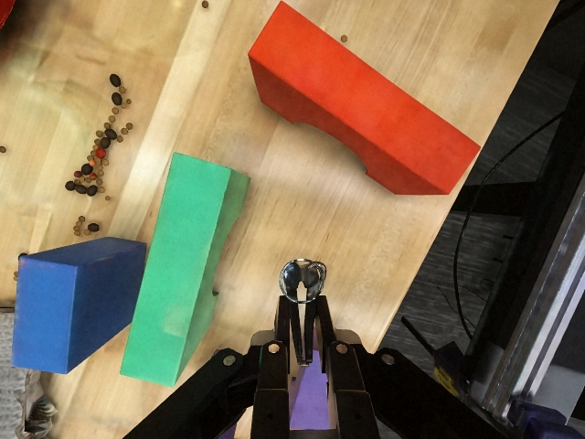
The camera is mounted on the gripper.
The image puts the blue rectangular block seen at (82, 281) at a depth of 15.5cm.
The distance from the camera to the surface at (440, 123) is 14.4cm.
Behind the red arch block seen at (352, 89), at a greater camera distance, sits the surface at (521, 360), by 11.3cm.
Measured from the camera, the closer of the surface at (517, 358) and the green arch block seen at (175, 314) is the green arch block seen at (175, 314).
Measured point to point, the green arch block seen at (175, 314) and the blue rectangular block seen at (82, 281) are 6.6cm apart.
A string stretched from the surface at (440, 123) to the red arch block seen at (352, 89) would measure 5.8cm.
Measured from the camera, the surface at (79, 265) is 15.0cm away.
